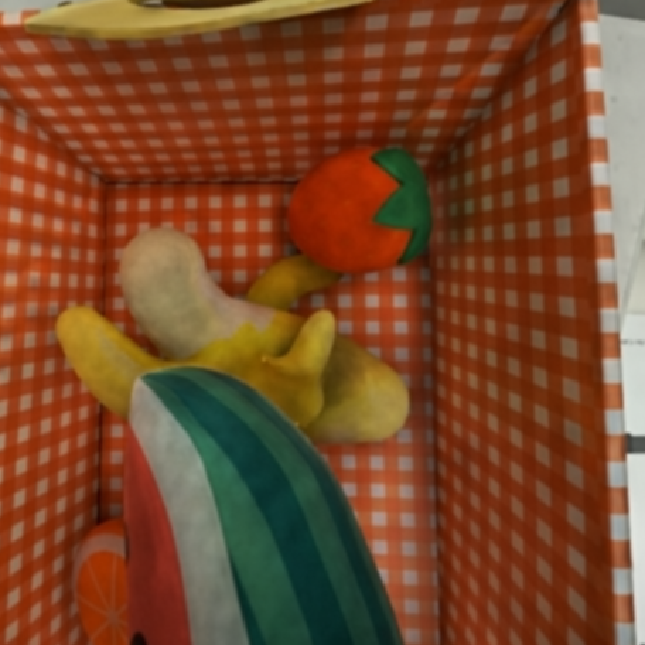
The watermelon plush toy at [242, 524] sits 101mm from the camera.
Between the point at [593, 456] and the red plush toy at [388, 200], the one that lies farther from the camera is the red plush toy at [388, 200].
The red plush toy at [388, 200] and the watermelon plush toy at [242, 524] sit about 112mm from each other.
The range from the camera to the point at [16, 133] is 172mm.
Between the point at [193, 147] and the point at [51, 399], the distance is 105mm.
